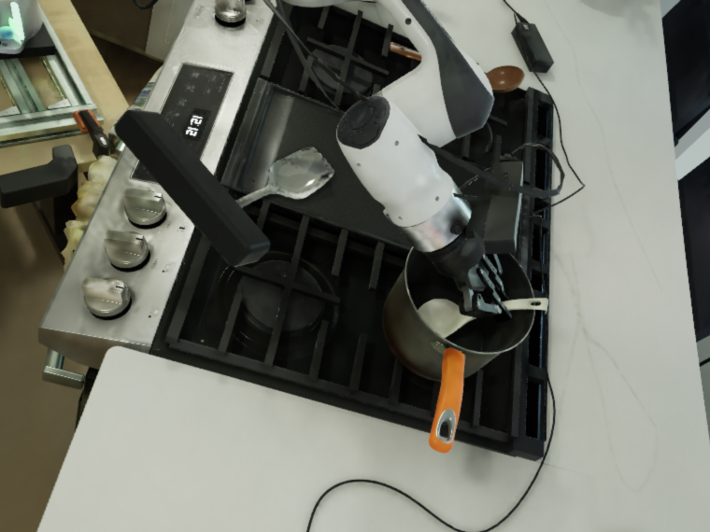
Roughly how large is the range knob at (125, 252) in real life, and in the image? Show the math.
Physical span ≈ 4.6 cm
Opposite edges: (124, 267), (127, 231)
Apparent span = √((127 − 124)² + (267 − 231)²) = 36 px
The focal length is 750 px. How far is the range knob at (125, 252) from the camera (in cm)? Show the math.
Distance from the camera = focal length × physical span / apparent span = 750 × 4.6 / 36 = 95.8 cm
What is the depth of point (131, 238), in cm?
95.5
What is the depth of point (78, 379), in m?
1.01
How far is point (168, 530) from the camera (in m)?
0.84
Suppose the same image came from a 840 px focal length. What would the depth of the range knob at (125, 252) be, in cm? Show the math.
Distance from the camera = focal length × physical span / apparent span = 840 × 4.6 / 36 = 107.3 cm
